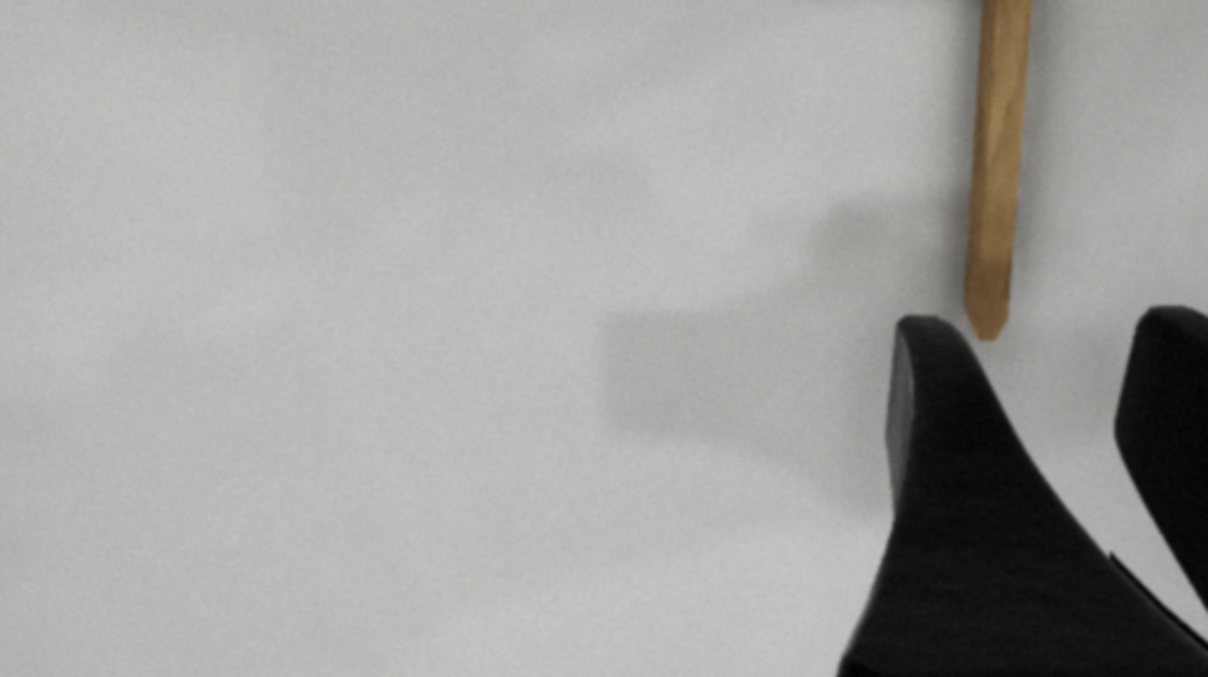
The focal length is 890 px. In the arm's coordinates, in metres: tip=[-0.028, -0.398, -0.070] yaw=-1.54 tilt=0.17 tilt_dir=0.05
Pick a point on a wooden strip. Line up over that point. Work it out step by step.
Wooden strip: pixel (1003, 141)
Going straight down, the gripper lands at: (990, 320)
Offset right in the picture ≈ 0.000 m
Offset up in the picture ≈ 0.028 m
Picture right, in the arm's axes = (cos(yaw), sin(yaw)) = (cos(-1.54), sin(-1.54)) = (0.031, -1.000)
Picture up, in the arm's axes = (-sin(yaw), cos(yaw)) = (1.000, 0.031)
Move = offset right * picture right + offset up * picture up = 0.000 * (0.031, -1.000) + 0.028 * (1.000, 0.031) = (0.028, 0.001) m
Goal = tip + move = (-0.028, -0.398) + (0.028, 0.001) = (0.000, -0.397) m
Distance to move = sqrt(0.028^2 + 0.001^2) = 0.028 m
Already lined up (within 0.02 m)? 0.028 >= 0.02, so no
